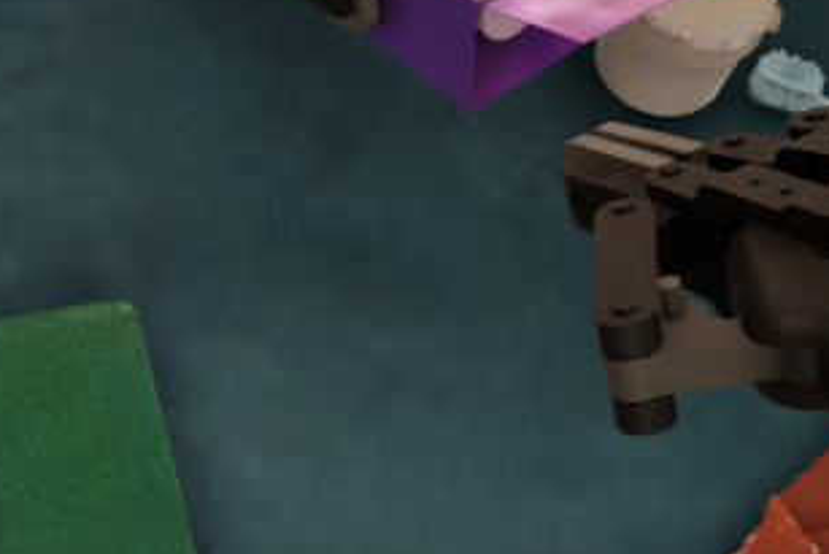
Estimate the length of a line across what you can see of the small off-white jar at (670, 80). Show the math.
Real span ≈ 4.6 cm
Edges: (594, 55), (715, 95)
Span in pixels = √((715 − 594)² + (95 − 55)²) = 127 px
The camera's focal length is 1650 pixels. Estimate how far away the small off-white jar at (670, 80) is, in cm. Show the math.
Distance = focal length × real span ÷ span in pixels = 1650 × 4.6 ÷ 127 = 59.8 cm
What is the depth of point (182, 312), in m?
0.561
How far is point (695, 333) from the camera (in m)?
0.310
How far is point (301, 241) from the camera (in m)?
0.577
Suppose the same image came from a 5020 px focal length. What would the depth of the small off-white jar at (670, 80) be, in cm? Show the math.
Distance = focal length × real span ÷ span in pixels = 5020 × 4.6 ÷ 127 = 181.8 cm
